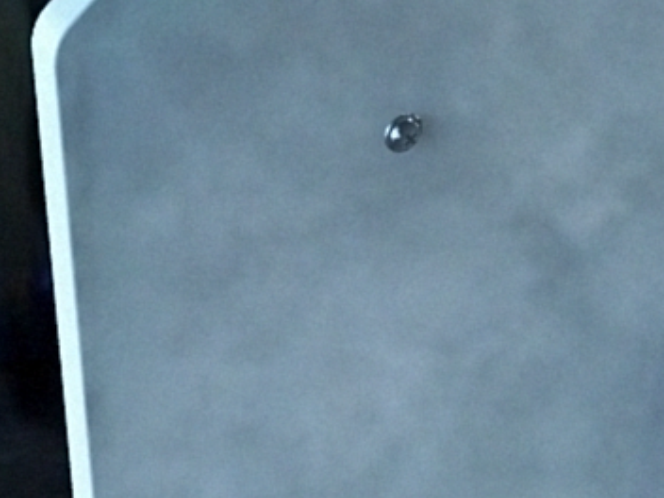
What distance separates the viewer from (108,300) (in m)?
0.797

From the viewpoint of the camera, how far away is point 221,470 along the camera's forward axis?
838mm

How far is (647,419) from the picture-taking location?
2.961 ft

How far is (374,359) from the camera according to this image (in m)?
0.846

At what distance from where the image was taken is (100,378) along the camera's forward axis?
2.646 ft

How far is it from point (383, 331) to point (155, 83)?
9.6cm

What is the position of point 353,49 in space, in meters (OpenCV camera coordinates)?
(0.005, -0.041, 0.799)

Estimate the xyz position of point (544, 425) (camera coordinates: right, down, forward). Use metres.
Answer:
(0.049, 0.041, 0.885)

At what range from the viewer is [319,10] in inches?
31.06

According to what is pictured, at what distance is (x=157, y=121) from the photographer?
0.781m

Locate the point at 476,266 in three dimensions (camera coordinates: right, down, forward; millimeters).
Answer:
(32, 4, 848)

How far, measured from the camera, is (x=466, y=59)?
81.7cm

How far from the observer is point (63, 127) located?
76.9 centimetres
